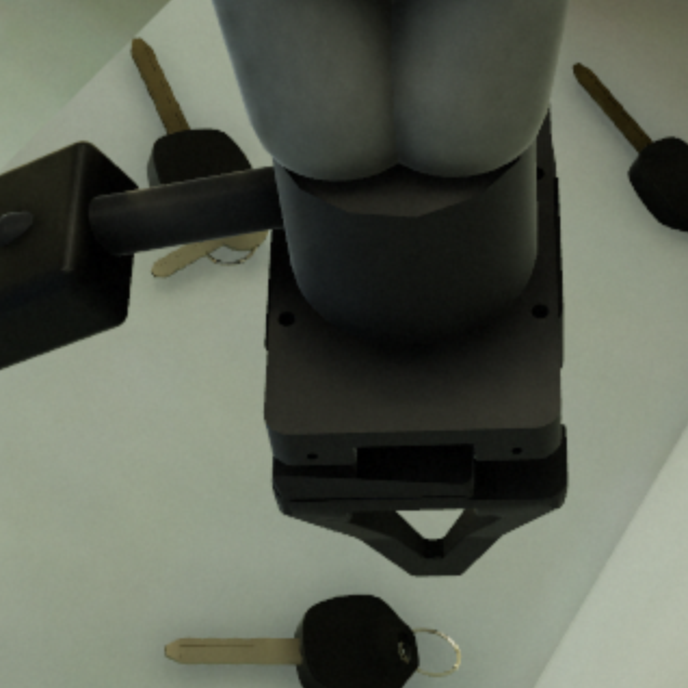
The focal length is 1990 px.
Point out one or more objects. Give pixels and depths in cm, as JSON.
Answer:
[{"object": "black key", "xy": [349, 671], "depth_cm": 58.0}]

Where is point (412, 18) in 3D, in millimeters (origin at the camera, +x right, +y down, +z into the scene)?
(14, -64, 399)

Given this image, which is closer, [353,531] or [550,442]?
[550,442]

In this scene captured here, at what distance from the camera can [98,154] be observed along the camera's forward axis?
463 mm

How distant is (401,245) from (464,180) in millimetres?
19

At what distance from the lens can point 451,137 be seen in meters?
0.401

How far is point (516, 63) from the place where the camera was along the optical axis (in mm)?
397

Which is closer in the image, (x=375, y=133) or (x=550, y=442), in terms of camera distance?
(x=375, y=133)

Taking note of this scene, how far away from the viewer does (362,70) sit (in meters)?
0.399

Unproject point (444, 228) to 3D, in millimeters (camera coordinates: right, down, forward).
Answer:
(21, -24, 412)

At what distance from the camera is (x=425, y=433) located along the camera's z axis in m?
0.431

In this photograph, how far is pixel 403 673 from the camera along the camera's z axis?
0.586 meters

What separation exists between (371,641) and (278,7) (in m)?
0.247

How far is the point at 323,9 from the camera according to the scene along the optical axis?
0.396 metres

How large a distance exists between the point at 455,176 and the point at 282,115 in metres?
0.038

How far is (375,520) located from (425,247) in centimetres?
9.6

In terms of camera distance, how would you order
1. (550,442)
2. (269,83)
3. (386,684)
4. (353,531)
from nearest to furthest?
1. (269,83)
2. (550,442)
3. (353,531)
4. (386,684)

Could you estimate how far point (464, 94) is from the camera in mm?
397
